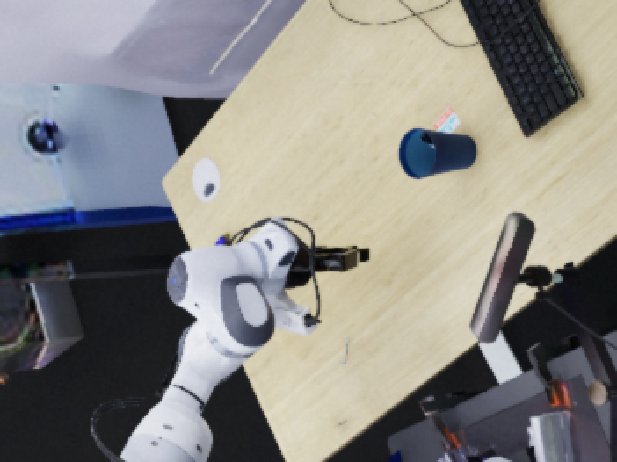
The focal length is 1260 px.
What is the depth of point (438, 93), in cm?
222.7
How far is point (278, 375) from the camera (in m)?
2.629
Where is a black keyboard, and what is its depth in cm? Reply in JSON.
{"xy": [512, 0], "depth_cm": 205.9}
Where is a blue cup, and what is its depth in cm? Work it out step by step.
Pixel: (442, 160)
Endpoints: (399, 153), (476, 153)
Apparent span = 476 - 399 = 77 px
True span: about 13.4 cm
Depth = focal length * true span / apparent span = 1260 * 13.4 / 77 = 219.3 cm
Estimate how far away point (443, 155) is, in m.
2.101
